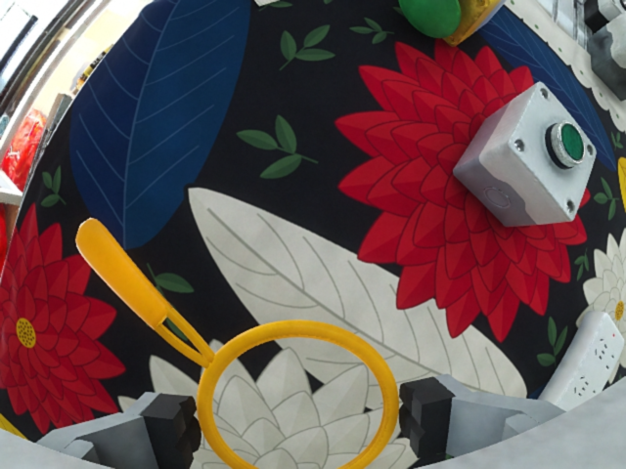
How far is the gray box near (547, 156) beyond where the jaws currently end, along the gripper axis? Report lengths in cm. Answer in JSON.
Answer: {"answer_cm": 5.4}
Which direction, left or right, aligns the end effector with the gray box near (547, 156)? Answer in JSON.
Answer: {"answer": "right"}
